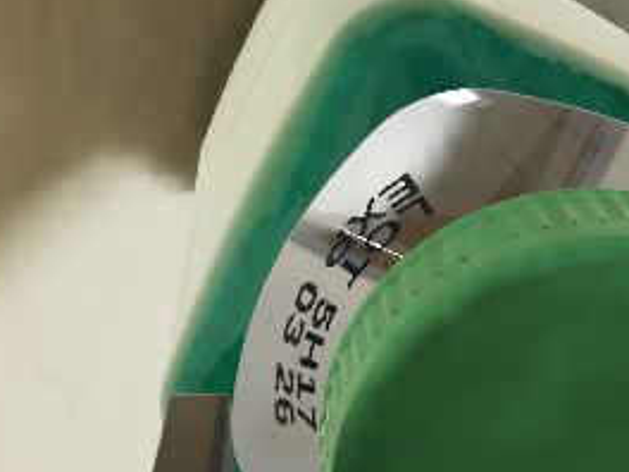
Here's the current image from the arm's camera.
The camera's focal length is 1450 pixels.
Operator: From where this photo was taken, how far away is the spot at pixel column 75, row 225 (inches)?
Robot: About 14 inches
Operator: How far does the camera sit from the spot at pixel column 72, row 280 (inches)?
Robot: About 14 inches
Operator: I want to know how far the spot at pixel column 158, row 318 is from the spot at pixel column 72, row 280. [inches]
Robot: About 1 inch
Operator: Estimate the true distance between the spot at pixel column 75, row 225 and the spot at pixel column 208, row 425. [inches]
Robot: About 8 inches
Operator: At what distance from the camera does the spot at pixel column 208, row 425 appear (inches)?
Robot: About 6 inches
